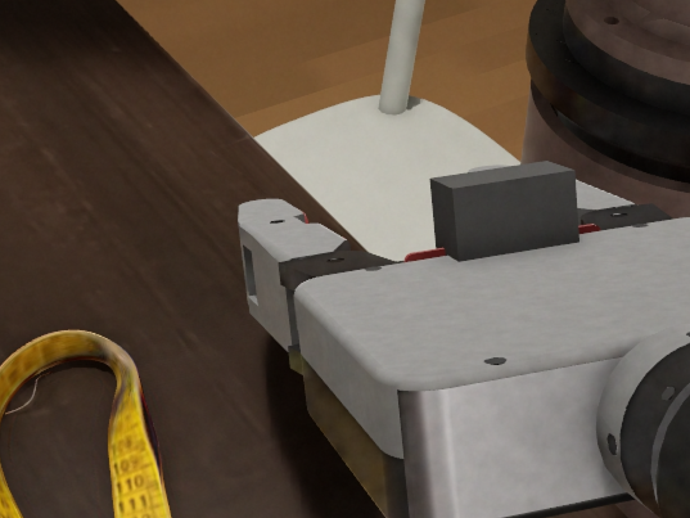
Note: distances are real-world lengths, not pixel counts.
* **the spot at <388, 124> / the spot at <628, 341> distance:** 0.991 m
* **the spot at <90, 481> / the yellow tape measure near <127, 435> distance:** 0.024 m
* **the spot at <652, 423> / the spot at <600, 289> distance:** 0.076 m
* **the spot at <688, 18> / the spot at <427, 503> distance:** 0.303 m
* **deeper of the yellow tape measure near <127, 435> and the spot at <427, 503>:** the yellow tape measure near <127, 435>
